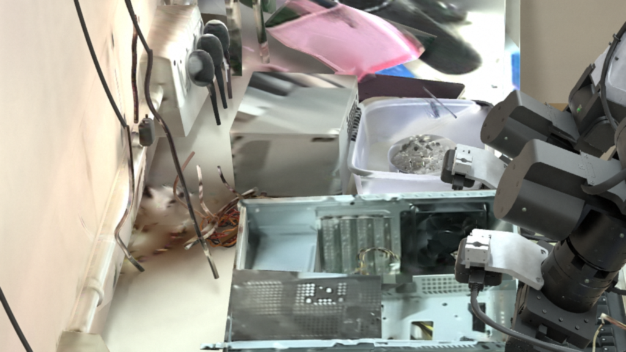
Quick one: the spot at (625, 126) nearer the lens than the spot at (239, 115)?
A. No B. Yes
B
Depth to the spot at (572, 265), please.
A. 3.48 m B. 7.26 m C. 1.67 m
C
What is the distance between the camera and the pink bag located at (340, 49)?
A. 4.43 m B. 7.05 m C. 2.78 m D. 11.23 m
C
